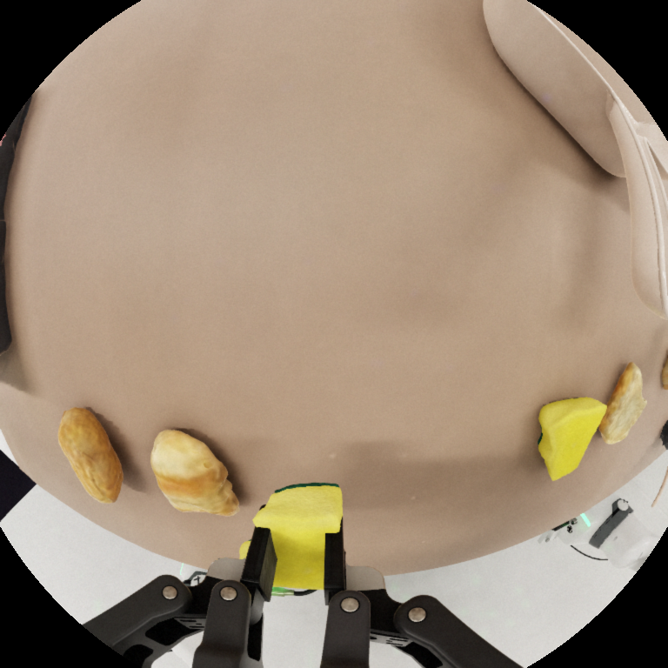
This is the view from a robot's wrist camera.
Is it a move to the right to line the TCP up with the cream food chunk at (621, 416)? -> Yep.
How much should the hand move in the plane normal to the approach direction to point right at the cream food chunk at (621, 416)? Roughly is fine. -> Right 29 centimetres, down 1 centimetre.
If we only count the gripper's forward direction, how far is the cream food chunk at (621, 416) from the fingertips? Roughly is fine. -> 4 centimetres.
